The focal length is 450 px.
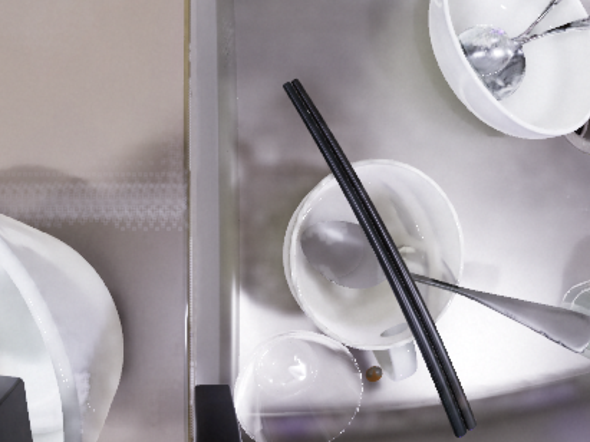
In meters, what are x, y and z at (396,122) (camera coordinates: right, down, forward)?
(0.083, -0.077, 0.348)

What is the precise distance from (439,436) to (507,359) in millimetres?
96

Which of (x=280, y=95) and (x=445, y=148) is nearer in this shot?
(x=280, y=95)

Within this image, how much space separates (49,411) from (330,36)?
1.069 feet

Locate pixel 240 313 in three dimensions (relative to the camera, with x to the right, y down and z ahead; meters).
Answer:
(-0.038, 0.067, 0.318)

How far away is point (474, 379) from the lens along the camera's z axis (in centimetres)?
33.8

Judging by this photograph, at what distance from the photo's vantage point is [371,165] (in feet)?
0.86

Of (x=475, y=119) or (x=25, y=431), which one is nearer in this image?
(x=25, y=431)

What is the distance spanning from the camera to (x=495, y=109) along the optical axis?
0.29 metres

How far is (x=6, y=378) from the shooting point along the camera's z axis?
0.242 feet

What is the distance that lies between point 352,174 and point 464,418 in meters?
0.17

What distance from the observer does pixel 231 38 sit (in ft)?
1.08

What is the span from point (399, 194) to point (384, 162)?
0.167 ft

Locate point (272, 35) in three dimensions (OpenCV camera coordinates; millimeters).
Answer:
(-14, -147, 335)

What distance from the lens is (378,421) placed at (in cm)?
32.2

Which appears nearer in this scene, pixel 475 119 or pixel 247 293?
pixel 247 293

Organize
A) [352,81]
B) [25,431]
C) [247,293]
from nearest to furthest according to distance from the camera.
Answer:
[25,431], [247,293], [352,81]

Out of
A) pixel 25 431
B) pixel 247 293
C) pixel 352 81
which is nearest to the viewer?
pixel 25 431

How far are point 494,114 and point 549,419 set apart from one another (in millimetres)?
238

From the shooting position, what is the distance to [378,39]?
0.35m

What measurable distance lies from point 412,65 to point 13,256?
35.1cm

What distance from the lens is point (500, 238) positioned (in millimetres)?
356

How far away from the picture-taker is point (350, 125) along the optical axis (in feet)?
1.12
